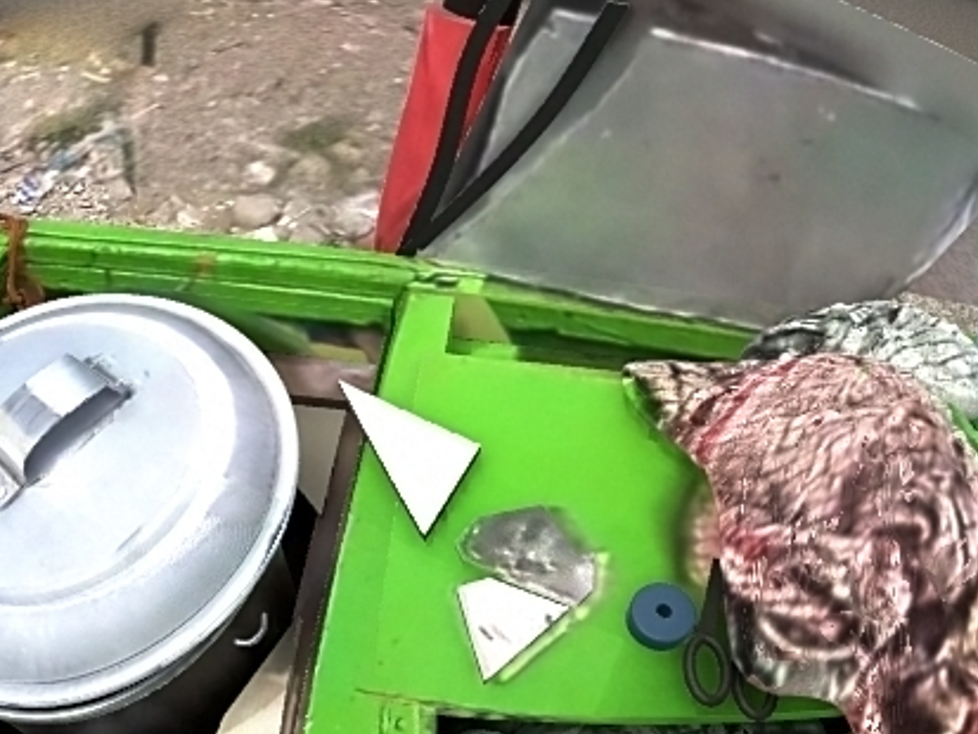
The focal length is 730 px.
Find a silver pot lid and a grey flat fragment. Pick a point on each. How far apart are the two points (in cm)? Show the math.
Silver pot lid: pixel (74, 586), depth ≈ 25.3 cm
Grey flat fragment: pixel (541, 559), depth ≈ 33.5 cm
Difference in the image plane ≈ 19.9 cm
Depth difference = 33.5 − 25.3 = 8.2 cm
Straight-line distance = √(difference in the image plane² + depth difference²) = √(19.9² + 8.2²) = 21.5 cm
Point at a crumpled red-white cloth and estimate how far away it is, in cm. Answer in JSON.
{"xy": [863, 496], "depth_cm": 31.0}
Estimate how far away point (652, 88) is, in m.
0.490
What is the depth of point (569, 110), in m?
0.487
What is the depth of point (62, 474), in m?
0.286
